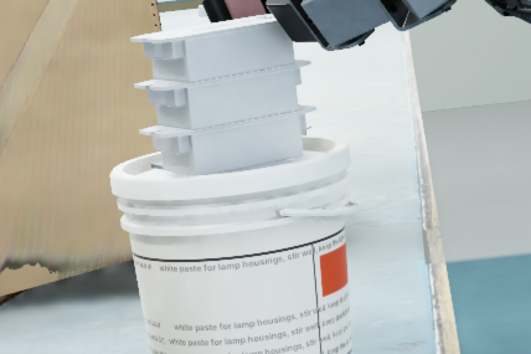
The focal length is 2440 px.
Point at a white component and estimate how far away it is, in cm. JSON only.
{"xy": [247, 104], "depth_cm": 119.6}
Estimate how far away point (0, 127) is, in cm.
145.3
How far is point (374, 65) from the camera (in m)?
2.526
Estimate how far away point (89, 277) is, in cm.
154.5
